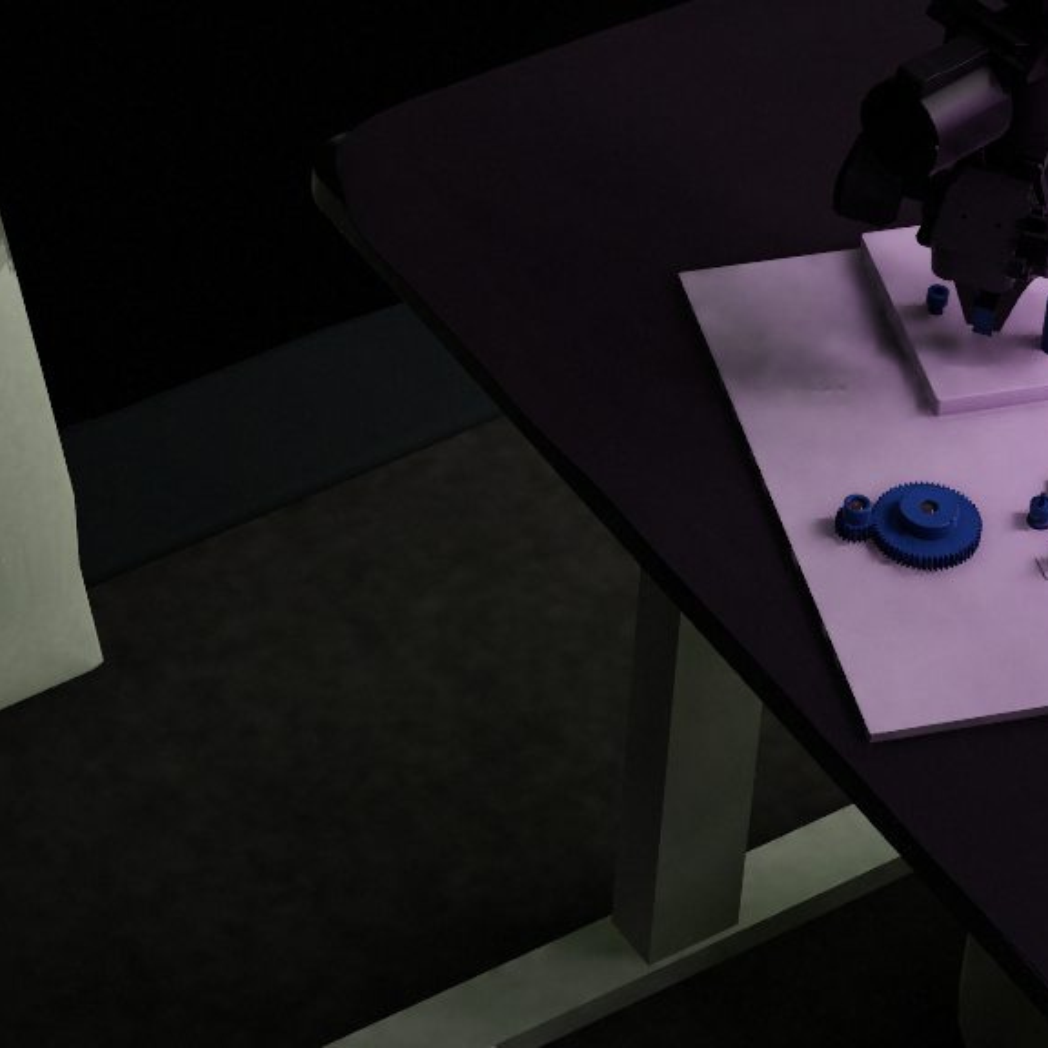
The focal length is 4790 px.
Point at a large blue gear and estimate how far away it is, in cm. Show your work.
Location: (896, 541)
Opposite edges: (875, 517), (980, 535)
Size in the image = √((980 − 875)² + (535 − 517)²) = 107 px
Real size ≈ 5.9 cm
Depth = focal length × real size / size in the image = 4790 × 5.9 / 107 = 264.1 cm
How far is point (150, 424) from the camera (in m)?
3.921
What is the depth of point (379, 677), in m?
3.760
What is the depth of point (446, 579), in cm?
384.3
